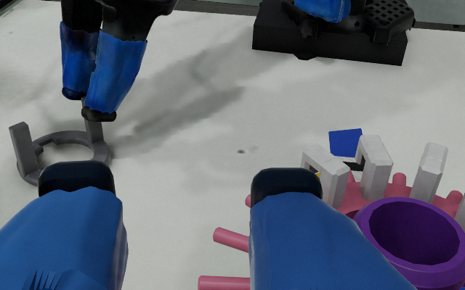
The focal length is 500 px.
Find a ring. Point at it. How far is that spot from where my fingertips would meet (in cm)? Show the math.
Where the fingertips would meet: at (181, 216), depth ≈ 7.9 cm
Ring: at (94, 141), depth ≈ 29.5 cm
Forward = object depth - fingertip depth = 29.5 - 7.9 = 21.6 cm
Right of the fingertips ≈ -7.3 cm
Down from the fingertips ≈ -1.4 cm
Straight-line distance = √(forward² + right² + down²) = √(21.6² + (-7.3)² + (-1.4)²) = 22.8 cm
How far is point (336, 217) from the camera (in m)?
0.065
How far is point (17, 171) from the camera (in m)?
0.281
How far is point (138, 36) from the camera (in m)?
0.248
